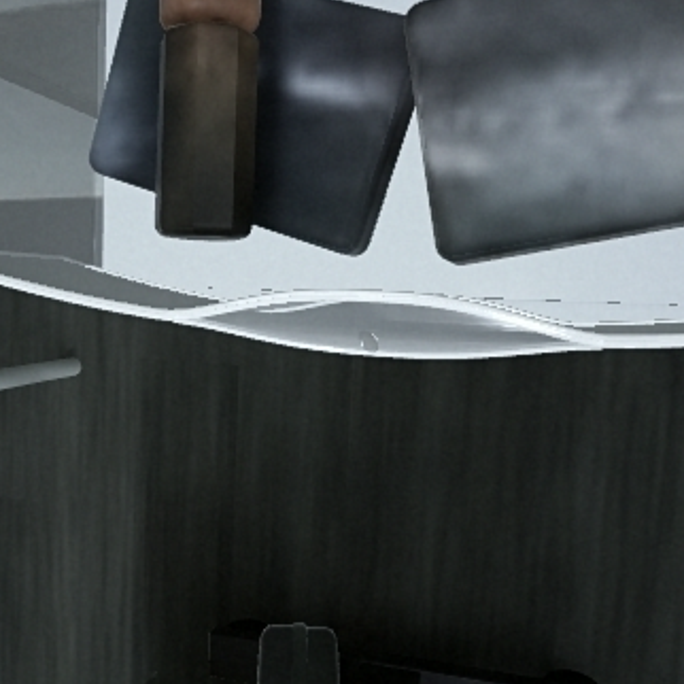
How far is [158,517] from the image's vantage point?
1106 mm

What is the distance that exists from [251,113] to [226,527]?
1.042 m

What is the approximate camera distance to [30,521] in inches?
45.91

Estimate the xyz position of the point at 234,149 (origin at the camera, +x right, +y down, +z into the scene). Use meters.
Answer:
(-0.017, -0.029, 0.105)

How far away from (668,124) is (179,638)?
3.890ft

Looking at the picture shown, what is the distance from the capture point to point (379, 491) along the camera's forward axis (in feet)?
3.336

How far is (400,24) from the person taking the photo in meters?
0.112

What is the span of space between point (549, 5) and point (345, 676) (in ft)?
3.220

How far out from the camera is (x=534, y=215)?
103mm

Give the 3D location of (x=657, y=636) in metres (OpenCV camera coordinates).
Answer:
(0.421, 0.397, 0.942)

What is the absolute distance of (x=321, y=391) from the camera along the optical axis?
1027 millimetres

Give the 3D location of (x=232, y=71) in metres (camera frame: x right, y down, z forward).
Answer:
(-0.017, -0.041, 0.103)

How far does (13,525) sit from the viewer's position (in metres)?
1.175

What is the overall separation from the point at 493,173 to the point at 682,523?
3.153 ft

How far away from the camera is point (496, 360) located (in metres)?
0.965

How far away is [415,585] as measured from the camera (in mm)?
1014
